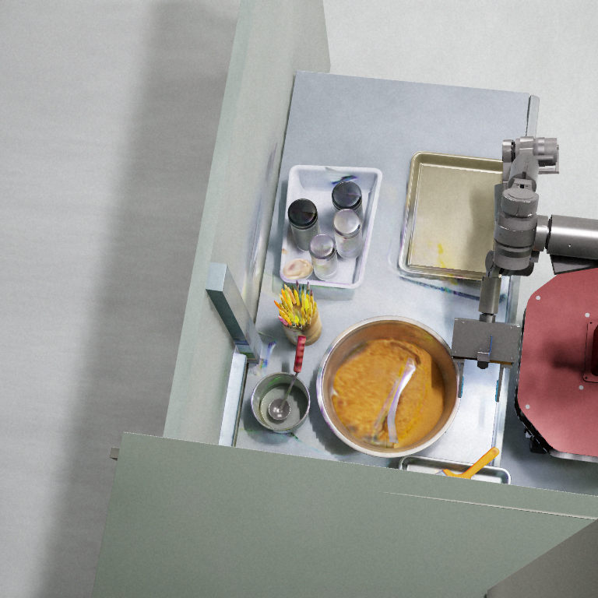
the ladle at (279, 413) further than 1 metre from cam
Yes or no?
Yes.
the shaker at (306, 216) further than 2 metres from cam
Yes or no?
Yes.
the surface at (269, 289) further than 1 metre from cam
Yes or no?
Yes.
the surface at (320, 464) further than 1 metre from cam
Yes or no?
Yes.
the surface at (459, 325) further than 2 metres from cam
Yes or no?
Yes.
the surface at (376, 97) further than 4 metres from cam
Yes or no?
No.
